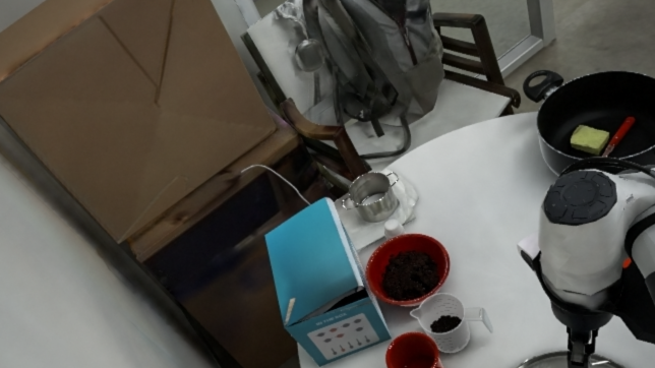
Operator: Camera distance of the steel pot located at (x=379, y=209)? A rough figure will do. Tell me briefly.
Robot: Depth: 4 ft.
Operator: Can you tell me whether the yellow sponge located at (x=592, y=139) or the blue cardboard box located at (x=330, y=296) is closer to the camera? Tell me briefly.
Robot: The blue cardboard box is closest.
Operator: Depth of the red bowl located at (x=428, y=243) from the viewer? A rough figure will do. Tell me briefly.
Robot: 4 ft, roughly.
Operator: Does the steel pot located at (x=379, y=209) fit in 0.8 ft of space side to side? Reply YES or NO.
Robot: YES
